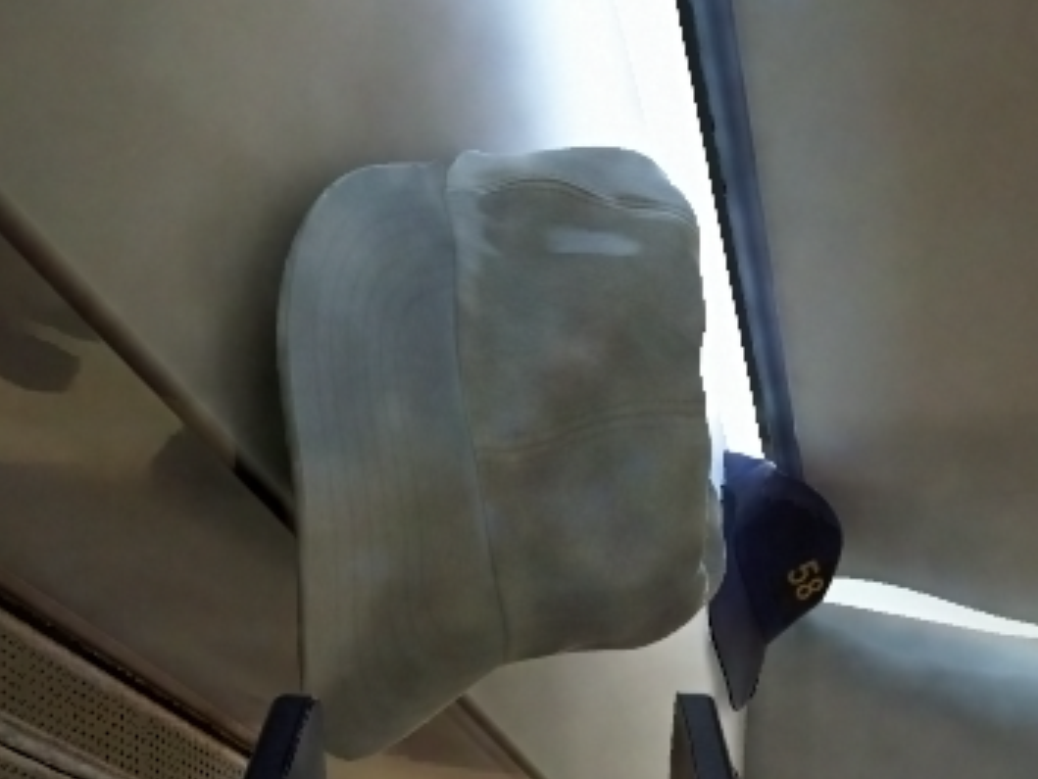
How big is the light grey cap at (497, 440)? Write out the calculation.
True size ≈ 17.0 cm
Edge pixels: (474, 149), (516, 664)
Apparent size = √((516 - 474)² + (664 - 149)²) = 517 px
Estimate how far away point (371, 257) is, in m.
0.248
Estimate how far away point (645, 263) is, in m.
0.297
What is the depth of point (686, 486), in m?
0.301
